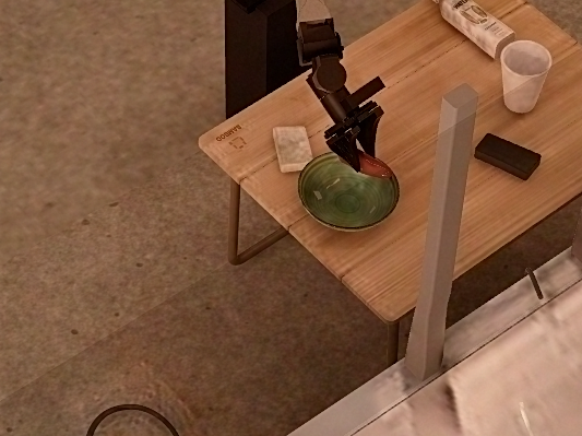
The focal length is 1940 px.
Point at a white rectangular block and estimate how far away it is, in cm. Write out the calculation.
Position in the image: (292, 140)
Edge pixels: (276, 151), (308, 144)
Size in the image = sqrt((308 - 276)**2 + (151 - 144)**2) = 33 px
Actual size ~ 6.7 cm
Distance = focal length * actual size / size in the image = 1940 * 6.7 / 33 = 393.9 cm
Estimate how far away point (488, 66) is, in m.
4.084
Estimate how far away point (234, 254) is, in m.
4.221
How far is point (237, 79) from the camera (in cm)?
440.7
